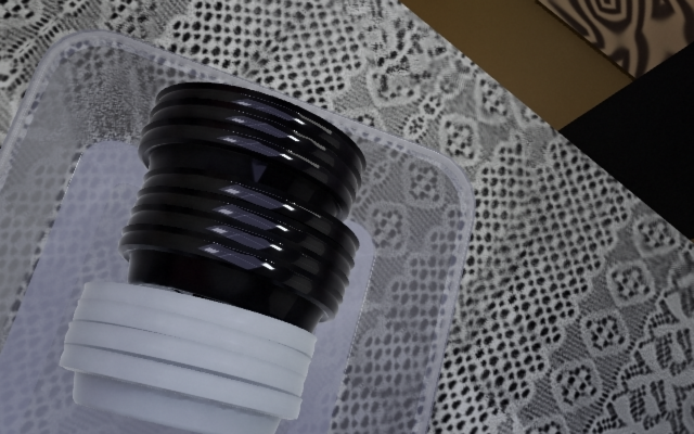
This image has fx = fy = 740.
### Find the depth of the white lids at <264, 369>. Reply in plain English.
Close to 22.8 cm.

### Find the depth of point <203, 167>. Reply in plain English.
Close to 24.3 cm.

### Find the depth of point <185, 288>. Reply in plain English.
Close to 23.3 cm.

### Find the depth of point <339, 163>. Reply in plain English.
Close to 25.6 cm.

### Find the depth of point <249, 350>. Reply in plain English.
Close to 22.6 cm.

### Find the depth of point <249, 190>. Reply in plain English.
Close to 23.6 cm.

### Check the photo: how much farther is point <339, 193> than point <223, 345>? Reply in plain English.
Depth difference is 3.6 cm.

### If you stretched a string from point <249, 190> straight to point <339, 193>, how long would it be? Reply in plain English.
roughly 3.6 cm

